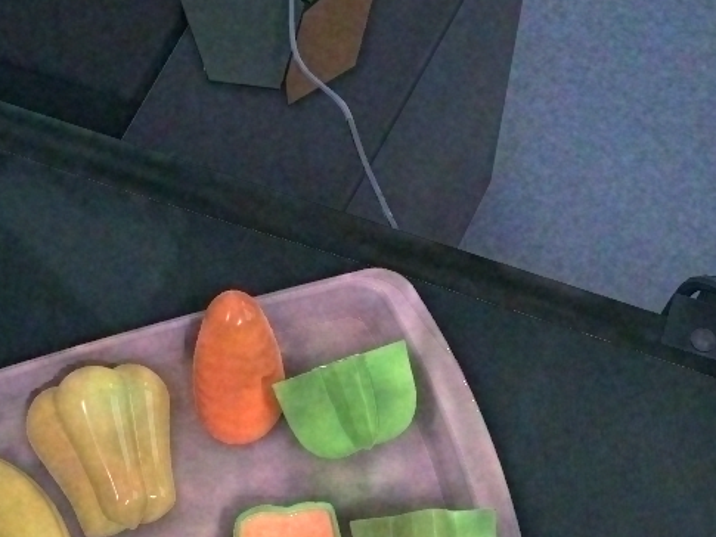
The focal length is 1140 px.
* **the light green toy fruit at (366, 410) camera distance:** 14.5 in
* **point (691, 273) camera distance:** 51.2 in
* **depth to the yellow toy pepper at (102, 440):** 15.0 in
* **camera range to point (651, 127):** 55.1 in
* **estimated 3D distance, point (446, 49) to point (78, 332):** 19.6 in
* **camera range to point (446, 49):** 33.8 in
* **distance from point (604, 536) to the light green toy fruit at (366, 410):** 3.8 in
